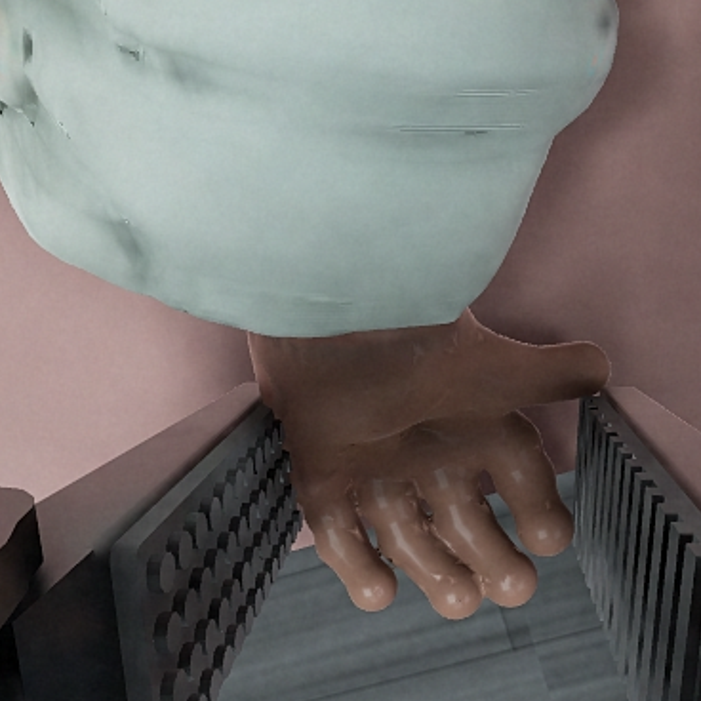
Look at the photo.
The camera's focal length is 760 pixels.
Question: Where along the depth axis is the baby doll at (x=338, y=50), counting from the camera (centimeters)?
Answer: 6.5 cm

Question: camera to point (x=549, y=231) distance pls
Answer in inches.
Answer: 4.2 in

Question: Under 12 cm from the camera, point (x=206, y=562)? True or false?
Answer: true

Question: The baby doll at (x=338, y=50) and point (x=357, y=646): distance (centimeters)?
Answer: 96.1 cm

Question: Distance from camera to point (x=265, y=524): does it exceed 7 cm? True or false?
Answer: true

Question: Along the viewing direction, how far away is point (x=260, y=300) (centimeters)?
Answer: 8.1 cm

